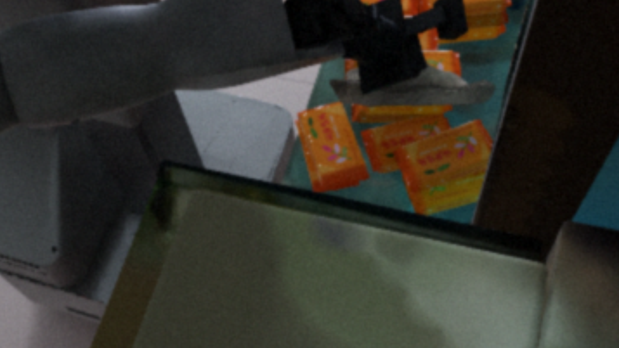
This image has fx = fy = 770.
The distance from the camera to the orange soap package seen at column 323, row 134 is 105.8 cm.
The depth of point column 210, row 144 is 154.9 cm.
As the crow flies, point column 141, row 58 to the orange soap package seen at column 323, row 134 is 38.0 cm.
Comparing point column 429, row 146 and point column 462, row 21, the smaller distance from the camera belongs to point column 462, row 21.
